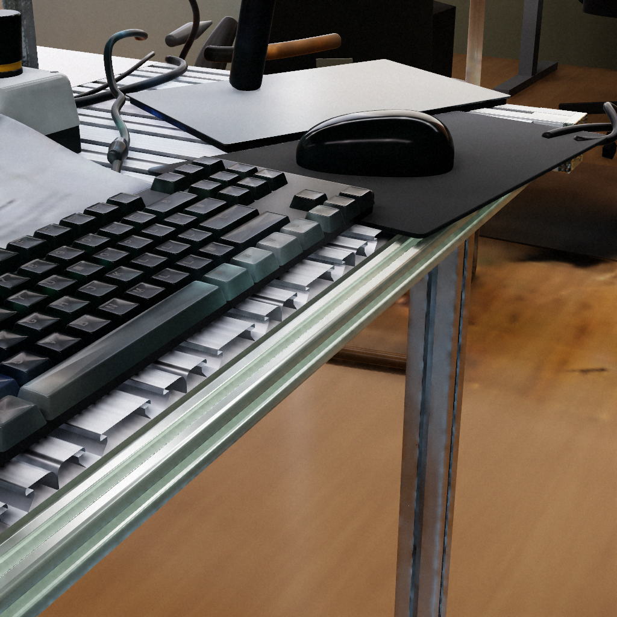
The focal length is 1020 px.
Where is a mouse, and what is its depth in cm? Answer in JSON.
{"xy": [372, 143], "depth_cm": 65.7}
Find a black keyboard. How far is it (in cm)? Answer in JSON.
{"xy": [153, 289], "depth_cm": 44.6}
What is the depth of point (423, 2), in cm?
184.0
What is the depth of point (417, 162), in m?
0.659
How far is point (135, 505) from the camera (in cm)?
38.3
